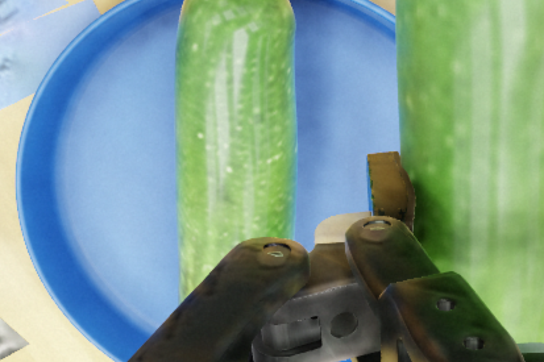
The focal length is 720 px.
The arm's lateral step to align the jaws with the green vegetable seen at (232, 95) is 68mm left.
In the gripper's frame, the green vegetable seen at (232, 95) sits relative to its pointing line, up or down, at 4mm up.
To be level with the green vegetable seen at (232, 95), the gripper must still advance 57mm.
